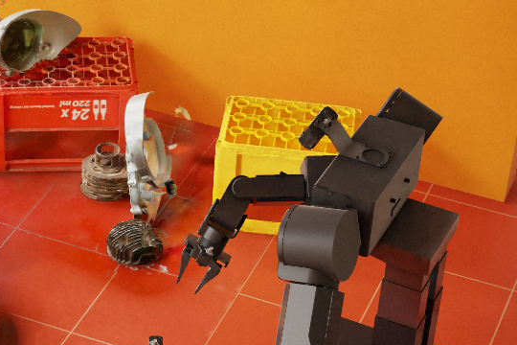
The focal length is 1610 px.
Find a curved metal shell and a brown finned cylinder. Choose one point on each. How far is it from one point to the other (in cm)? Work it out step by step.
Curved metal shell: at (24, 29), depth ≈ 424.6 cm
Brown finned cylinder: at (107, 167), depth ≈ 415.5 cm
Gap across the image ≈ 42.9 cm
Depth gap = 424.6 - 415.5 = 9.1 cm
Straight-line distance = √(gap across the image² + depth gap²) = √(42.9² + 9.1²) = 43.9 cm
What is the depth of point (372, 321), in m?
3.819
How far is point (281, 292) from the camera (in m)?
3.898
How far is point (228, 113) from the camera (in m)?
4.081
